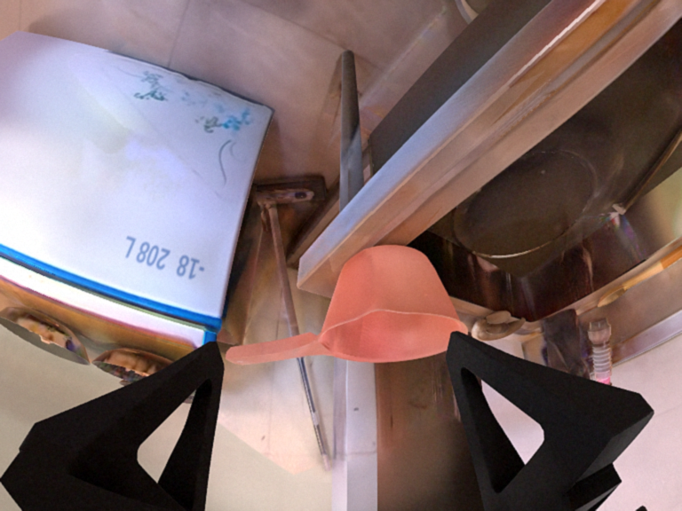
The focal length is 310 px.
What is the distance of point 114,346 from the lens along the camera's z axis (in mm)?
493

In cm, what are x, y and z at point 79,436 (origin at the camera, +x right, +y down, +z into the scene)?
(-5.0, 3.5, 3.6)

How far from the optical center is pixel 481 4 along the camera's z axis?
2.010 ft

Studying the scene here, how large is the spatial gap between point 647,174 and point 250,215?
3.966 ft

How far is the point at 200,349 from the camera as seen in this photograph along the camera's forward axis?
3.74 inches

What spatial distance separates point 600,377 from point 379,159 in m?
0.47

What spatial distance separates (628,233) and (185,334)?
2.642ft

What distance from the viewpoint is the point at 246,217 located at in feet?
3.68

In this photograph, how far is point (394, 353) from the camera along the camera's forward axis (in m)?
0.36

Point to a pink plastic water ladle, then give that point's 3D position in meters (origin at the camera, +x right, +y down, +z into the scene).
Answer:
[386,286], at (0.040, 0.027, 0.263)

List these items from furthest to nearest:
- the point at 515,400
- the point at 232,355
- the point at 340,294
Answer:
the point at 232,355 → the point at 340,294 → the point at 515,400

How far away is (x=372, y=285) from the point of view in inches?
10.57

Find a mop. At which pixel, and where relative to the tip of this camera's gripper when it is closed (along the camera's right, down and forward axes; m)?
(282,192), offset (-0.238, -0.295, 1.117)

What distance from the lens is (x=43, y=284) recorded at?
33.4 cm

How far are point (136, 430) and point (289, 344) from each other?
0.887 ft

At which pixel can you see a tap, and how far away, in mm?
(600, 365), 306 mm

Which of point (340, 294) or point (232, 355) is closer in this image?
point (340, 294)

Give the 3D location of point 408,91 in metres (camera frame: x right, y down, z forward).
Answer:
(0.106, -0.255, 0.422)

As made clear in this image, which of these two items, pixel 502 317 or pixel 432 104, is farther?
pixel 502 317

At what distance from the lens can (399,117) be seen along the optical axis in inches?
16.75
